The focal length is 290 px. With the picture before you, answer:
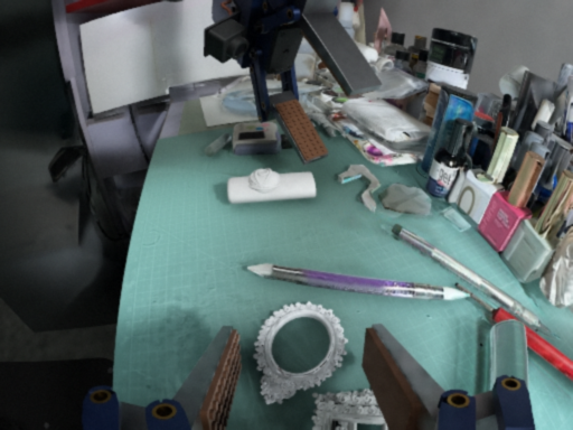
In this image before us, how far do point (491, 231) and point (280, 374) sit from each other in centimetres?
18.1

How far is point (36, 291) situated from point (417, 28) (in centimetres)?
129.6

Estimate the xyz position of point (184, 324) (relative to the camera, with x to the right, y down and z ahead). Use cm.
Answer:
(-5.4, 5.7, 14.1)

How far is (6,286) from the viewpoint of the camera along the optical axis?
2.111ft

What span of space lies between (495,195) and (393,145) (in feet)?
0.402

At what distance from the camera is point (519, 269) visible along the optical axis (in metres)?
0.159

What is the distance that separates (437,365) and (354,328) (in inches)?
1.89

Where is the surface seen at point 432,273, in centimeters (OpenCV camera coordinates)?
(9.2, 3.7, 16.7)

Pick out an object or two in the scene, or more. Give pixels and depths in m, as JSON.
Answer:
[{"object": "white wipes packet", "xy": [390, 124], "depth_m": 0.273}, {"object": "wide black jar", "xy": [445, 46], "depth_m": 0.257}]

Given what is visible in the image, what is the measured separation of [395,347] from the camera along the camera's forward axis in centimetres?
9.3

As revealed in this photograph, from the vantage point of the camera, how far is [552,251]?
13.5cm

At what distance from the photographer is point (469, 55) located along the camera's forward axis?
25.3cm

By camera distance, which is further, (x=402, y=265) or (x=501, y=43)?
(x=501, y=43)

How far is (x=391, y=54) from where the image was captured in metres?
0.385

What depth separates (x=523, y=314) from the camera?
0.430 ft

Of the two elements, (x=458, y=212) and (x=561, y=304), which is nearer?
(x=561, y=304)

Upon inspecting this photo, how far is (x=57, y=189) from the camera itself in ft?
1.819
